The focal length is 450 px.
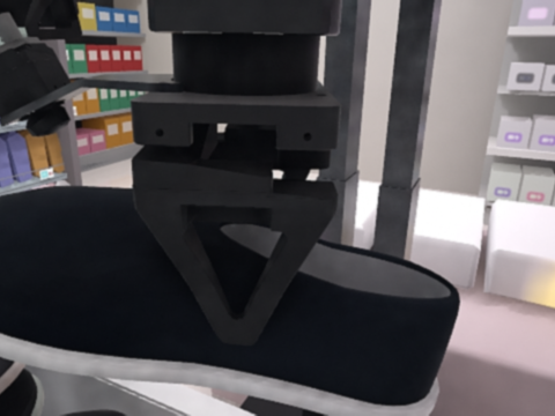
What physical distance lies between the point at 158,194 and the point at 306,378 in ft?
0.341

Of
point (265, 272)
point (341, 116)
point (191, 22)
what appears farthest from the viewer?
point (341, 116)

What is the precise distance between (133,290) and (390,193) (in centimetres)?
52.4

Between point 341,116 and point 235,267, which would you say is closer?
point 235,267

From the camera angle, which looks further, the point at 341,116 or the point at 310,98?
the point at 341,116

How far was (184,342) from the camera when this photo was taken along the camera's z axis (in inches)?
7.25

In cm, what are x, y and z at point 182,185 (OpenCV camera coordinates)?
(-3.1, -0.7, 14.3)

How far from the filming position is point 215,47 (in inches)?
5.93

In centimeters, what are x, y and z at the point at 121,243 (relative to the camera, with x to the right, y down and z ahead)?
(-6.1, 1.4, 17.4)

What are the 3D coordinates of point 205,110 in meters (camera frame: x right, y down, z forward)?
(-0.022, -0.029, 0.134)

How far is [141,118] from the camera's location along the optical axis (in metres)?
0.135

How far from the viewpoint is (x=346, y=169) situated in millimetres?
673

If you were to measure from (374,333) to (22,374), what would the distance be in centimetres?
30.2

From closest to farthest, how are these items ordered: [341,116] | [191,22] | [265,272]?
[191,22] → [265,272] → [341,116]

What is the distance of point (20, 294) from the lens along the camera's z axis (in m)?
0.170

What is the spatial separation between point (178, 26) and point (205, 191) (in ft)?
0.170

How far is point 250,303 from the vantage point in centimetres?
17.7

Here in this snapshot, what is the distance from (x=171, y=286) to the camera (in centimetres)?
17.6

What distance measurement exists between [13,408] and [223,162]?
0.287 metres

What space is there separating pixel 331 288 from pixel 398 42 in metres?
0.490

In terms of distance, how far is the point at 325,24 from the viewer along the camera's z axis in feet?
0.459

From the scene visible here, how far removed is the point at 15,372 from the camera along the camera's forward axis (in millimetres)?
307

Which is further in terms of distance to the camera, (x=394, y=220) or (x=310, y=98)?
(x=394, y=220)
